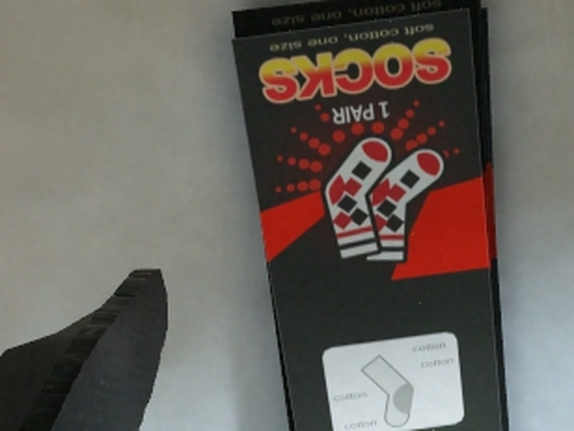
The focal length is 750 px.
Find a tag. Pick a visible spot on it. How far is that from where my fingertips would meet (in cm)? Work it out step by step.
Where the fingertips would meet: pixel (397, 251), depth ≈ 14.1 cm
Tag: pixel (377, 124), depth ≈ 20.8 cm
Forward = object depth - fingertip depth = 20.8 - 14.1 = 6.7 cm
Right of the fingertips ≈ -0.1 cm
Down from the fingertips ≈ -3.2 cm
Total distance = √(forward² + right² + down²) = √(6.7² + (-0.1)² + (-3.2)²) = 7.4 cm
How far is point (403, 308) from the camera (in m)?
0.224
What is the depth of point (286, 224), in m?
0.216
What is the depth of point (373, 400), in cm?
23.2
